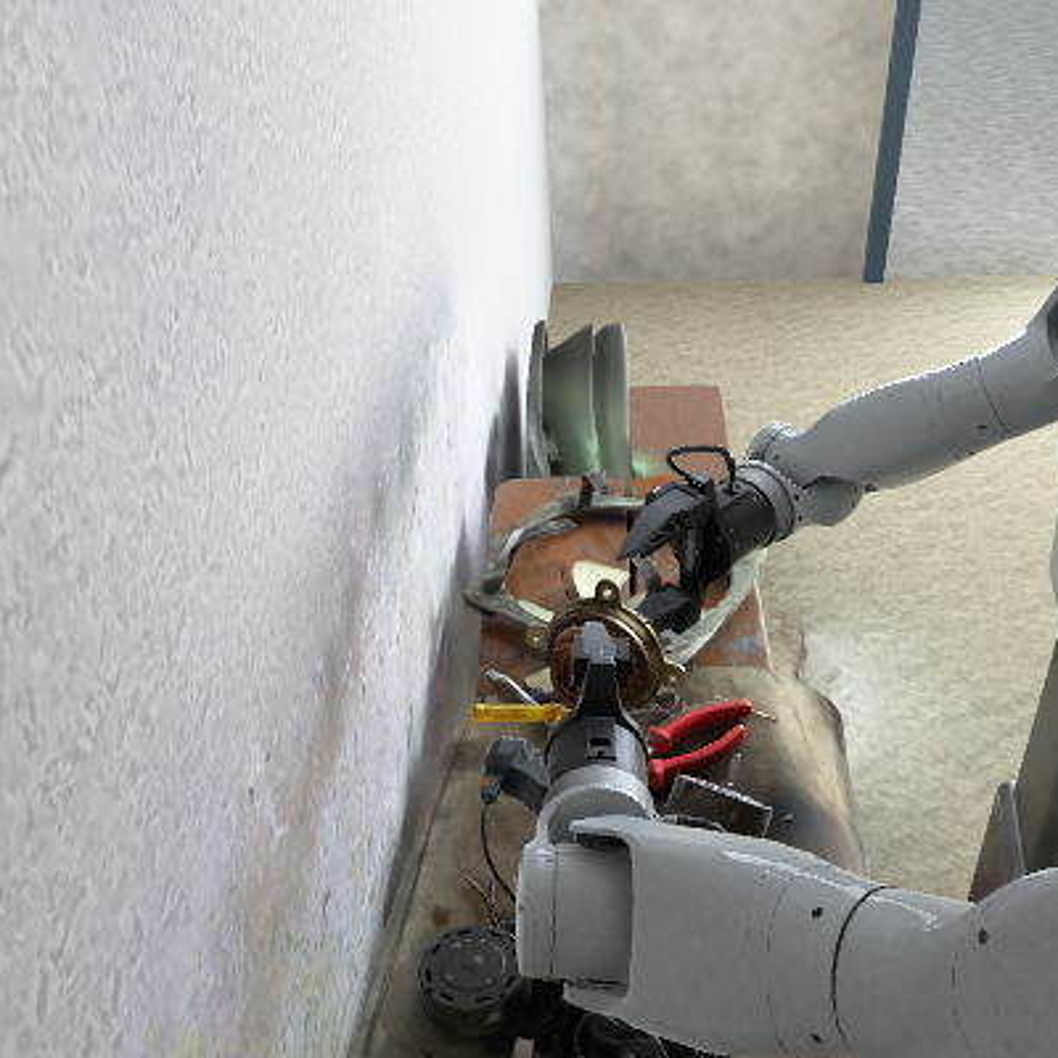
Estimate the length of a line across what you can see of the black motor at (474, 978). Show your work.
Real span ≈ 9.1 cm
Endpoints: (474, 925), (474, 1036)
Span in the image = 1036 − 925 = 111 px
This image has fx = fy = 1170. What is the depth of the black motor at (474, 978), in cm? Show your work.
Depth = focal length × real span / span in the image = 1170 × 9.1 / 111 = 95.9 cm
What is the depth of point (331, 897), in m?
0.895
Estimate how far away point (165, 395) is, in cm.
58.4
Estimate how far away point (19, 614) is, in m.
0.446
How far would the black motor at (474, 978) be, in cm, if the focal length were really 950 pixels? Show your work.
Depth = focal length × real span / span in the image = 950 × 9.1 / 111 = 77.9 cm
